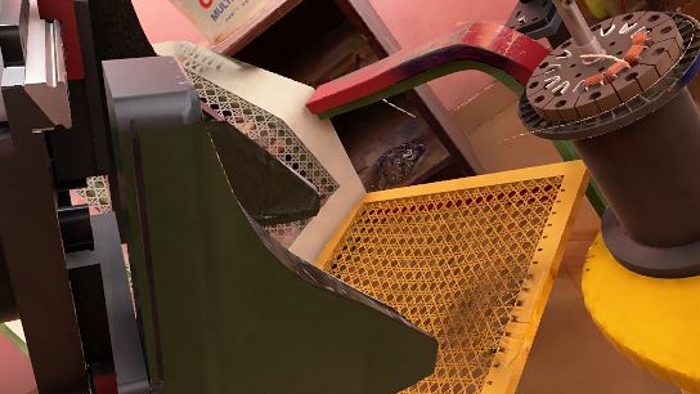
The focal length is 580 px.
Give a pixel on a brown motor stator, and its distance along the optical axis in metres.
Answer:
(646, 53), 0.465 metres

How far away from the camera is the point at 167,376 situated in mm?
101

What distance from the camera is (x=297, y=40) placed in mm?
1767

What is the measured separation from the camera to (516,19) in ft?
2.580

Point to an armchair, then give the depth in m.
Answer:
(351,204), 0.979 m

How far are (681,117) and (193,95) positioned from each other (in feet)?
1.658

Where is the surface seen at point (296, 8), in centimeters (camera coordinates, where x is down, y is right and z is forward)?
(-56.7, -16.2, 171.8)

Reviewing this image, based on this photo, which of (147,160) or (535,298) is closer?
(147,160)

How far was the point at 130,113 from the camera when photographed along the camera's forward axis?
7.8 centimetres

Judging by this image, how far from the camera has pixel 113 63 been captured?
0.090m

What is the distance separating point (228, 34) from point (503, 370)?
0.962m

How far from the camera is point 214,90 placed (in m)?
0.929

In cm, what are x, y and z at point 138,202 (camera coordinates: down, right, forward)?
(0.1, -3.1, 8.4)

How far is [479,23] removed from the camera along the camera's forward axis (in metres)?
0.681

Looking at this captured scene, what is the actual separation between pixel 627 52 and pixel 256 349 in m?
0.471

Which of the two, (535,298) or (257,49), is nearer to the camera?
(535,298)

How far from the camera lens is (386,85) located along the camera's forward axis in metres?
0.783

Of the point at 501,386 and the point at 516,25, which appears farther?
the point at 516,25
